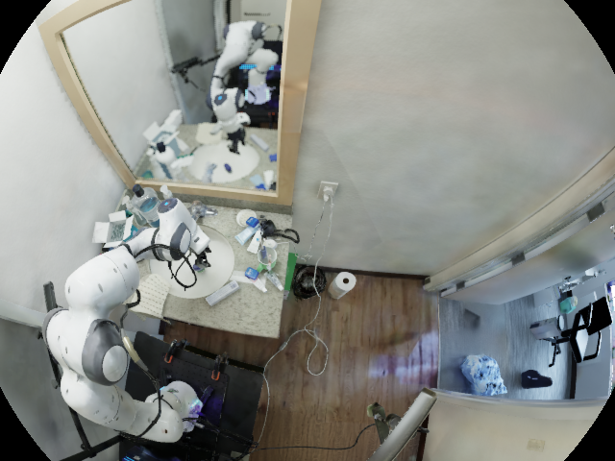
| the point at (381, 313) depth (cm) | 178.7 |
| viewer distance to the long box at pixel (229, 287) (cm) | 89.2 |
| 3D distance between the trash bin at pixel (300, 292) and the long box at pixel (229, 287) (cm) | 75.7 |
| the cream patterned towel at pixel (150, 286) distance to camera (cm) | 85.9 |
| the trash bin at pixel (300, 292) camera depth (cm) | 157.5 |
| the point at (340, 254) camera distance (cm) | 156.3 |
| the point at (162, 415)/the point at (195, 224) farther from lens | point at (195, 224) |
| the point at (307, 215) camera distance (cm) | 113.1 |
